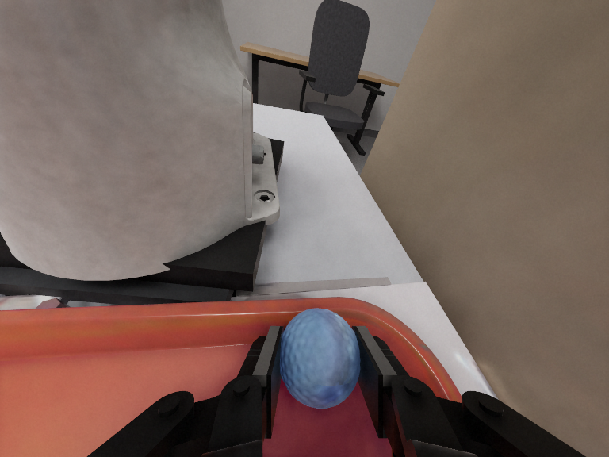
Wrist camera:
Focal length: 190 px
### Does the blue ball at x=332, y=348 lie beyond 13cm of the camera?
no

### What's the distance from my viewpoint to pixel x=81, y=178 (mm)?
~72mm

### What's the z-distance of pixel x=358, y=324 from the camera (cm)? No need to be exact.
~12cm

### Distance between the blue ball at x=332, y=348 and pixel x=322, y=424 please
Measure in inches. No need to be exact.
~2in

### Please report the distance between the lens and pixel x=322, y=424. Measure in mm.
~93mm

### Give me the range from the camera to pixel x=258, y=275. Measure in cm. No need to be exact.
~15cm

